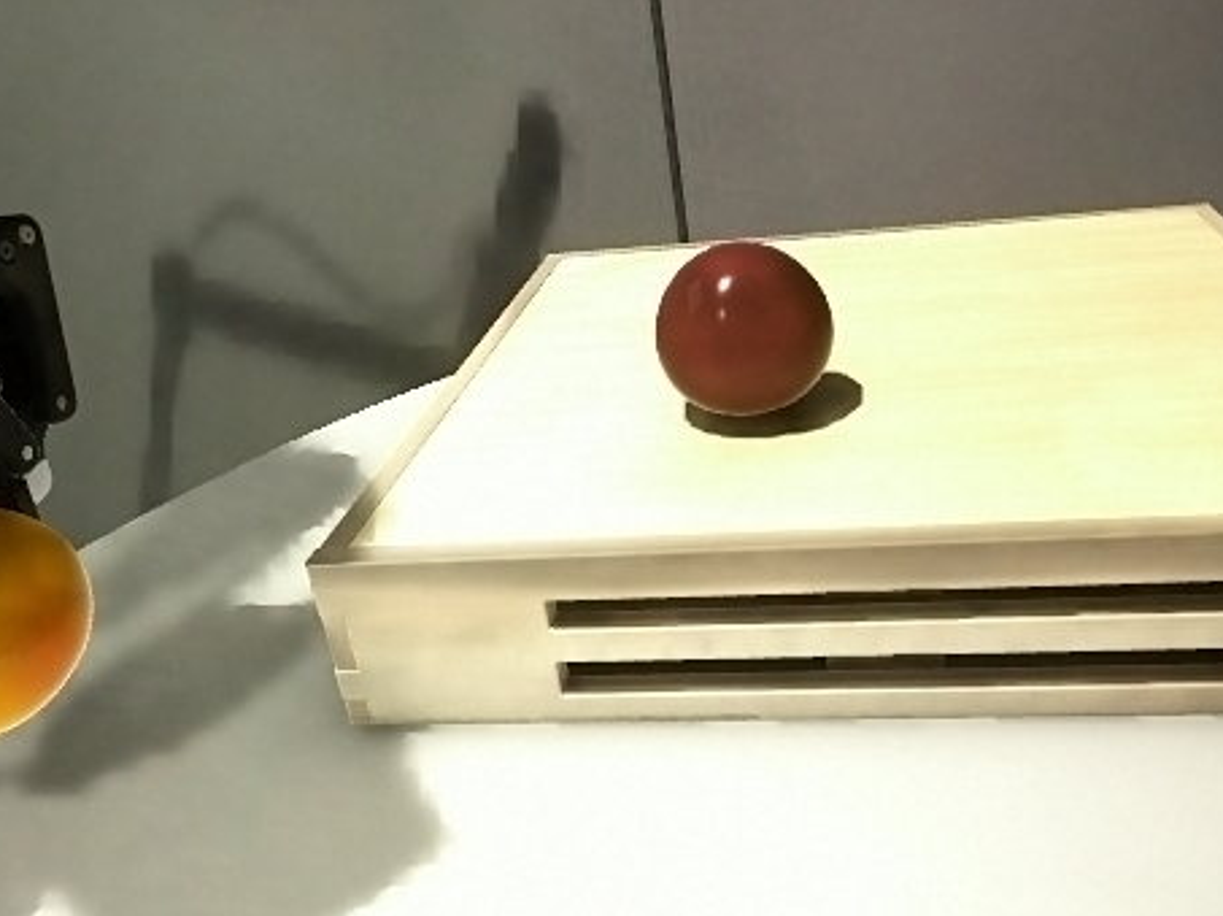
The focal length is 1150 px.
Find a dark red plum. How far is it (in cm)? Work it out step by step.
Position in the image: (708, 331)
Endpoints: (656, 328), (833, 328)
Size in the image = 833 - 656 = 177 px
Actual size ≈ 5.2 cm
Distance from the camera = focal length * actual size / size in the image = 1150 * 5.2 / 177 = 33.8 cm
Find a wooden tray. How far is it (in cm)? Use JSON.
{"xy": [1011, 387], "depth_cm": 35.1}
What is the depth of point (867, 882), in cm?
25.0
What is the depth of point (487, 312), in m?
1.339
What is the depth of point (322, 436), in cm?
51.8
